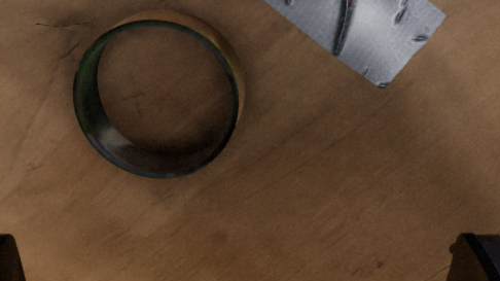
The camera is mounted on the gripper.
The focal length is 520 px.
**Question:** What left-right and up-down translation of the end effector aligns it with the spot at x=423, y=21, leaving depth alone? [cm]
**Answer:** 8.9 right, 1.6 up

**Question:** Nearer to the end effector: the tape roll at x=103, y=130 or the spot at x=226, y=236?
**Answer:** tape roll

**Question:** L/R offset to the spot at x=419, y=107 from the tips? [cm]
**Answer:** 9.4 right

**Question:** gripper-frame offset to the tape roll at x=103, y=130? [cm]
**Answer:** 7.6 left, 3.7 down, 15.7 forward

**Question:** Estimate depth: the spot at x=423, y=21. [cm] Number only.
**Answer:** 26.4

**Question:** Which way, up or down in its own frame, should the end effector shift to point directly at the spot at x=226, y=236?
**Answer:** down

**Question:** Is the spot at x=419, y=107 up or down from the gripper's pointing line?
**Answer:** down

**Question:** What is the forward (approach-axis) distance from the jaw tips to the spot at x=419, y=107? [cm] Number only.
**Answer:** 17.5

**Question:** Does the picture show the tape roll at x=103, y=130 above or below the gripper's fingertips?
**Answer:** above

